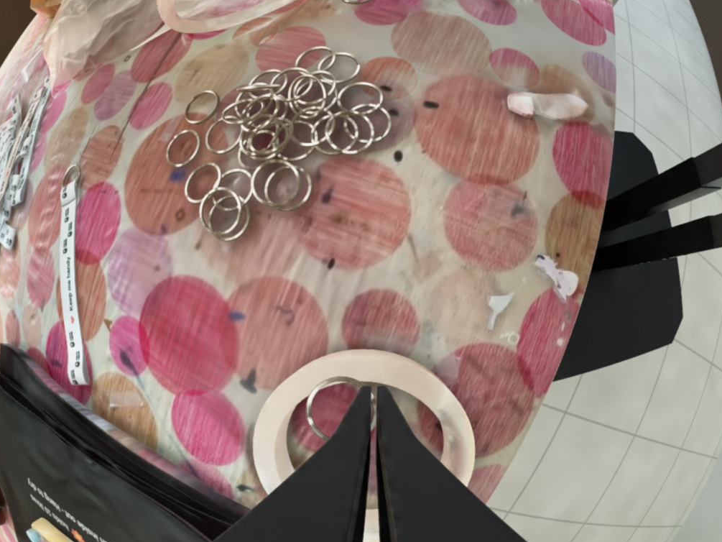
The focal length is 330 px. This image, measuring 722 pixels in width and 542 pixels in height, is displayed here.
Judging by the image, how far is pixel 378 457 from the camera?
8.6cm

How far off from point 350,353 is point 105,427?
161mm

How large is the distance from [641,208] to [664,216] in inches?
14.52

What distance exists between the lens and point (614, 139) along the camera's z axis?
0.653 metres

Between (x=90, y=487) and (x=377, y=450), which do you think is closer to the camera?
(x=377, y=450)

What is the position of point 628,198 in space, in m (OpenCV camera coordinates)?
(0.522, -0.142, 0.477)

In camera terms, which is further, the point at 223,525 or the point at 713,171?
the point at 713,171

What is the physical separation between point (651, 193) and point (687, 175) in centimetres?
9.8

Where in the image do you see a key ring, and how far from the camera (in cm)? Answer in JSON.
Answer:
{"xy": [351, 379], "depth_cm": 10.6}

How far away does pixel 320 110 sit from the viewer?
15.3 centimetres

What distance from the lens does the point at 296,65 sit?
0.164 meters

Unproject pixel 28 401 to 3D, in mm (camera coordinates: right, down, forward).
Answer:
(-244, 96, 136)

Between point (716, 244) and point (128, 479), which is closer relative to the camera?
point (128, 479)

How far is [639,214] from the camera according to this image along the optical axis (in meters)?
0.467

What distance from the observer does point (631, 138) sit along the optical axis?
0.650 meters

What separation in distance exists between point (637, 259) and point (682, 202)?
5.82 inches

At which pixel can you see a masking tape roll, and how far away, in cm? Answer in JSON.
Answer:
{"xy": [274, 465], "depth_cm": 12.7}

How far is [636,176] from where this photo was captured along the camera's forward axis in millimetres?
639

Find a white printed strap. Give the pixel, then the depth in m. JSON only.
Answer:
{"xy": [77, 363], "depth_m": 0.154}

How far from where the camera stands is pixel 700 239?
1.001 ft
